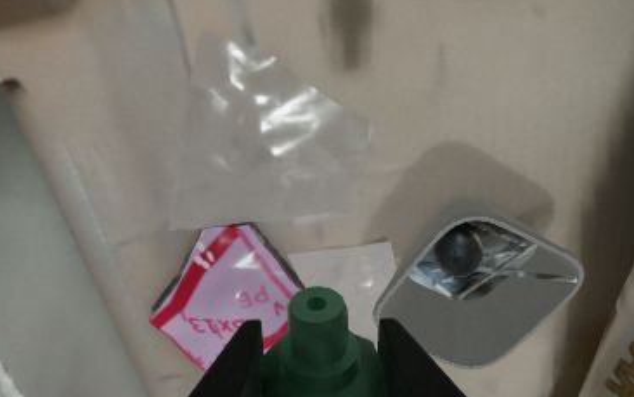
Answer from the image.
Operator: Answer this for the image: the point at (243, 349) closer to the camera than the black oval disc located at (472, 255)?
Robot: Yes
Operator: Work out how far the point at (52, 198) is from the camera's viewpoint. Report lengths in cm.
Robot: Approximately 32.9 centimetres
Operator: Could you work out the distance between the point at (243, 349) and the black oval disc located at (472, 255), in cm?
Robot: Approximately 25.9 centimetres
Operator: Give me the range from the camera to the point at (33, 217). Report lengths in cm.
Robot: Approximately 30.6 centimetres
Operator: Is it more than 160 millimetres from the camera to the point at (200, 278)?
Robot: Yes
